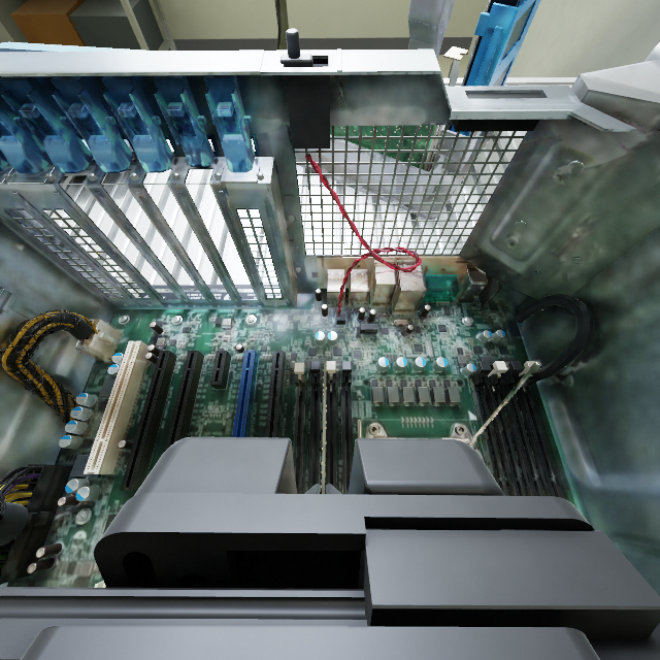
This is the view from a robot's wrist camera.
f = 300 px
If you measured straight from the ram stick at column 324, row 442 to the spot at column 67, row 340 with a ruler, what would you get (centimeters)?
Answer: About 19.3 centimetres, straight-line.
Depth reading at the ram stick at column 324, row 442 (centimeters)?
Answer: Around 14.1 centimetres.
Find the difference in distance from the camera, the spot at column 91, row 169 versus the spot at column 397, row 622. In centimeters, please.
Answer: 11.8 centimetres.
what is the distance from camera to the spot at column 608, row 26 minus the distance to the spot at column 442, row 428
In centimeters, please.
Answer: 81.9 centimetres farther.
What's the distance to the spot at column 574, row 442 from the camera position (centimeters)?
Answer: Estimated at 18.0 centimetres.
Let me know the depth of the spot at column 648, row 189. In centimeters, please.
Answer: I'd estimate 12.6 centimetres.
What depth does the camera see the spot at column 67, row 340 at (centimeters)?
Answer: 20.3 centimetres from the camera.
